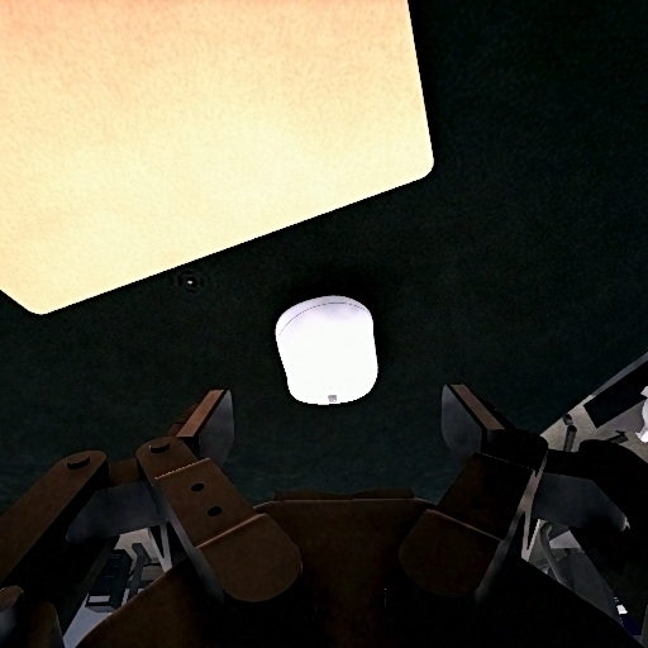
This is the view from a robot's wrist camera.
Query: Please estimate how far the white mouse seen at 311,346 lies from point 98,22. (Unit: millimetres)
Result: Looks like 152mm.
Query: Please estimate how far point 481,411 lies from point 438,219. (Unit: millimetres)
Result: Looks like 103mm.
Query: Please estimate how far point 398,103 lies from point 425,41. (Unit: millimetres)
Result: Looks like 21mm.
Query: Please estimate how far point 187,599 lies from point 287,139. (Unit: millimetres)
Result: Looks like 143mm.
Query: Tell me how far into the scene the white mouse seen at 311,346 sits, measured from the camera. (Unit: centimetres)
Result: I'd estimate 20.7cm.
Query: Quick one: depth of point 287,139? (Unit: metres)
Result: Maybe 0.146m.
